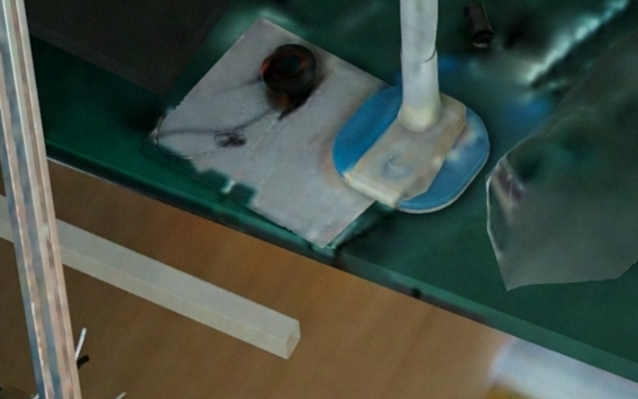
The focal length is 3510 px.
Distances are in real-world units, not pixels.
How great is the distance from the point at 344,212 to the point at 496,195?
0.159 metres

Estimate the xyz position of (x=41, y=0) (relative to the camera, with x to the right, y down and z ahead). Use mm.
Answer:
(-295, -212, 3731)

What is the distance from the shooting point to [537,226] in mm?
3493

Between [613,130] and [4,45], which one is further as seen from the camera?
[613,130]

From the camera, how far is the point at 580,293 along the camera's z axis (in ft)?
11.456

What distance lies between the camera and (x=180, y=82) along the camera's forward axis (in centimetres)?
368.5

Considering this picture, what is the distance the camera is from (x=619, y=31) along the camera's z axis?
369.8 cm

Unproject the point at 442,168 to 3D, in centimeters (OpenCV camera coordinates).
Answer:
(12.6, -3.2, 357.1)

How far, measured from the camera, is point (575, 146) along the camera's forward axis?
3535 mm

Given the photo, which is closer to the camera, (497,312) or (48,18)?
(497,312)

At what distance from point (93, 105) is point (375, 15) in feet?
1.040

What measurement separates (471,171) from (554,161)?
0.323 ft

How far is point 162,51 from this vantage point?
12.071ft

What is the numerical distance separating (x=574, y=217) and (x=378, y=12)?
37.2cm

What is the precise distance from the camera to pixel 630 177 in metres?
3.530

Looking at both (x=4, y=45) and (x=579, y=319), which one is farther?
(x=579, y=319)

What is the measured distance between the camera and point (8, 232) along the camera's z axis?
170.60 inches
